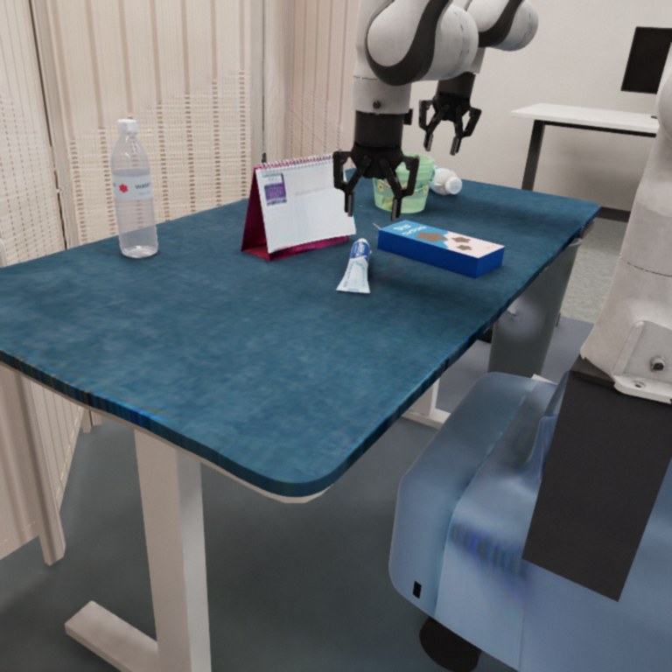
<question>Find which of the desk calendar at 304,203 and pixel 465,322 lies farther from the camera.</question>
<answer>The desk calendar at 304,203 is more distant.</answer>
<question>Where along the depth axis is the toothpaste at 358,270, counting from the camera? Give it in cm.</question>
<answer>It's about 101.9 centimetres away.</answer>
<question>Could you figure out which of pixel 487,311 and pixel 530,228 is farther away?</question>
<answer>Pixel 530,228 is the farther one.</answer>
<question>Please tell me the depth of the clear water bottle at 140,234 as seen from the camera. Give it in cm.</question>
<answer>104.3 centimetres or so.</answer>
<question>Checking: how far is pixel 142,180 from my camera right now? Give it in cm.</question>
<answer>Close to 100.9 centimetres.</answer>
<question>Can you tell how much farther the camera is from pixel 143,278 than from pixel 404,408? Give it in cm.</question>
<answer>Something like 27.6 centimetres.</answer>
